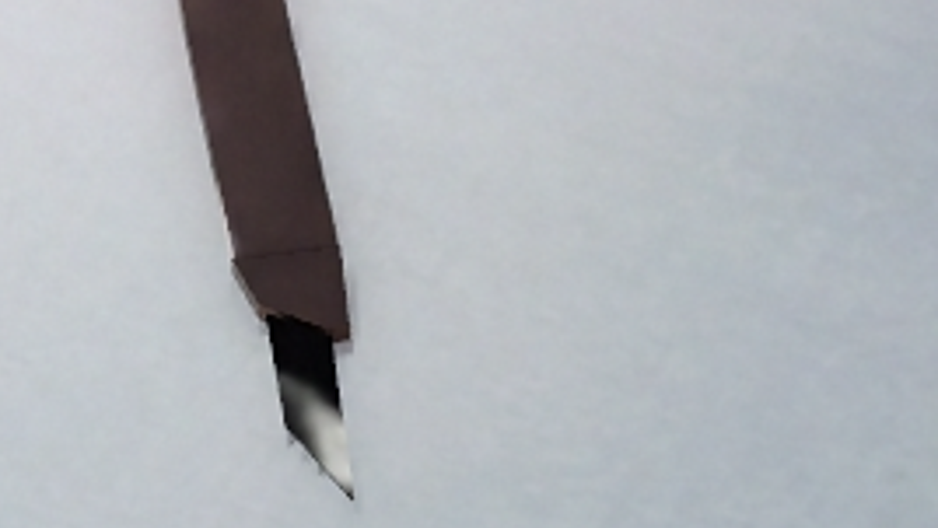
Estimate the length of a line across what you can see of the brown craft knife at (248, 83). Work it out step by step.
Physical span ≈ 1.4 cm
Edge pixels: (196, 93), (300, 74)
Span in the image = √((300 - 196)² + (93 - 74)²) = 106 px
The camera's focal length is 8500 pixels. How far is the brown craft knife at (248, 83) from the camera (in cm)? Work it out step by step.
Distance from the camera = focal length × physical span / span in the image = 8500 × 1.4 / 106 = 112.3 cm
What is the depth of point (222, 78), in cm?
113.2
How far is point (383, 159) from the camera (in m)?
1.12
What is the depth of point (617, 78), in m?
1.13
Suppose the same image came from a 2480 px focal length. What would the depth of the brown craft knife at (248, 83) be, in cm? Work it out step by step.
Distance from the camera = focal length × physical span / span in the image = 2480 × 1.4 / 106 = 32.8 cm
